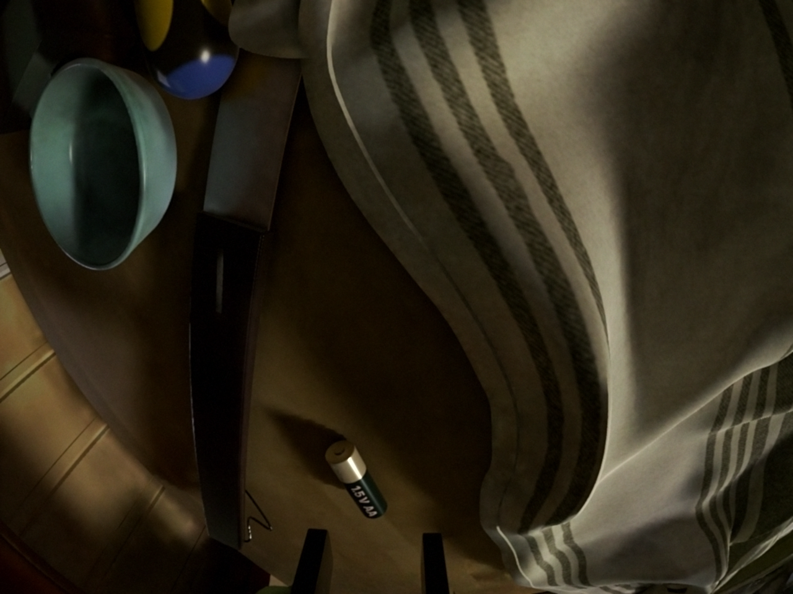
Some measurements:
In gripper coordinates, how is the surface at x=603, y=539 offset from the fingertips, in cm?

right by 13.1cm, then down by 6.4cm, then forward by 4.0cm

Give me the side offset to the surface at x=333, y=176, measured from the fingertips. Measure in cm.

left by 1.2cm

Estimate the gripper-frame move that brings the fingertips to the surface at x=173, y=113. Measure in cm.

left by 7.1cm, then up by 15.4cm, then forward by 2.1cm

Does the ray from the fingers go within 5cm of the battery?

yes

